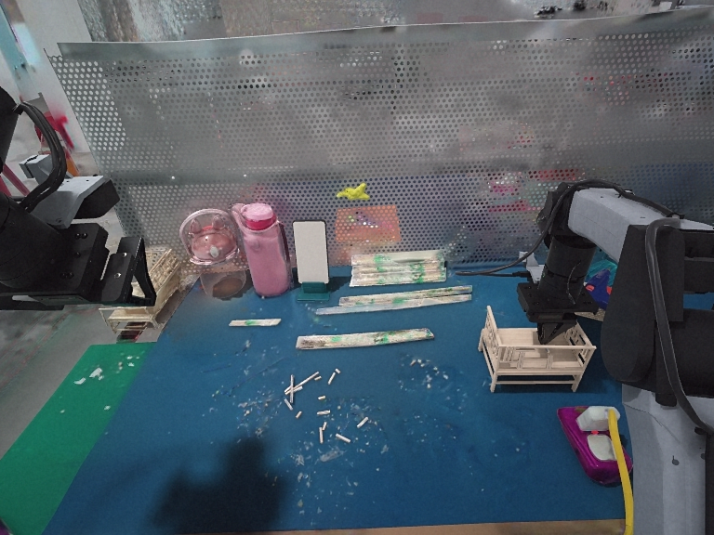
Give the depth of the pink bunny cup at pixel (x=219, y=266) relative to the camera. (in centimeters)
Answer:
84.2
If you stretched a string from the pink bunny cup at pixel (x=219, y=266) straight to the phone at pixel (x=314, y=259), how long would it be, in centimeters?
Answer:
20.3
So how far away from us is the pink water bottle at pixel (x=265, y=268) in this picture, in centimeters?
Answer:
85.1
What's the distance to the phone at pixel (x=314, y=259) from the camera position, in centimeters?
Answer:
85.7
